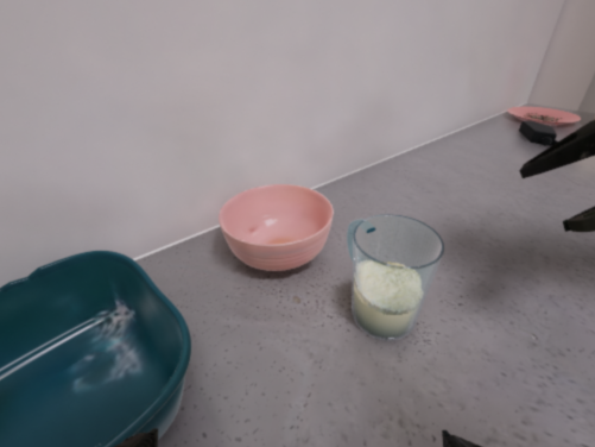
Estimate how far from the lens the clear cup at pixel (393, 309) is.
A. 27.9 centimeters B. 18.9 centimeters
A
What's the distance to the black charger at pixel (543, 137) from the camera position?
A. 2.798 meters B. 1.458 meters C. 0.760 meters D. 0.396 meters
C
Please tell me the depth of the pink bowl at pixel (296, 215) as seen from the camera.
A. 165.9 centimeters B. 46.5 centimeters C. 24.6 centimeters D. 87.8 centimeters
B
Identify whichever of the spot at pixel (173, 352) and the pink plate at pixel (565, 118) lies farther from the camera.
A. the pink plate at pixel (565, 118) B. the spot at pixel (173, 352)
A
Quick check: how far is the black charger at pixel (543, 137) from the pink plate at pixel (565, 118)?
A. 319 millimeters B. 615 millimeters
A
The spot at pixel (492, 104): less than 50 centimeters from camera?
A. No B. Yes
A
